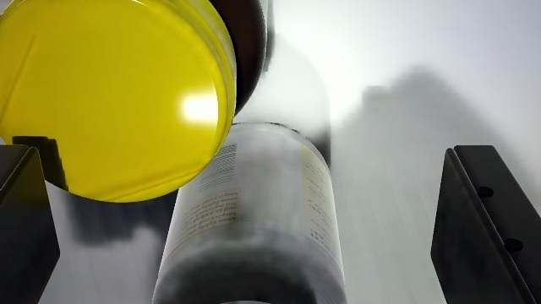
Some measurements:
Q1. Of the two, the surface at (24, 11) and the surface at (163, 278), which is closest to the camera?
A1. The surface at (24, 11).

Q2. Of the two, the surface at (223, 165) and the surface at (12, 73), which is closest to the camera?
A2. The surface at (12, 73).

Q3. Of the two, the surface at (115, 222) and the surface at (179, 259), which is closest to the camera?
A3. The surface at (179, 259).

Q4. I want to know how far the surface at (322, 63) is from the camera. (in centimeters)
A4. Roughly 21.1 centimeters.

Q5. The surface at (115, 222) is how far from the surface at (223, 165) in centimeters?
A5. Roughly 7.3 centimeters.

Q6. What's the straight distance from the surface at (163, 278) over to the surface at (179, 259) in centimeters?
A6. Roughly 0.7 centimeters.

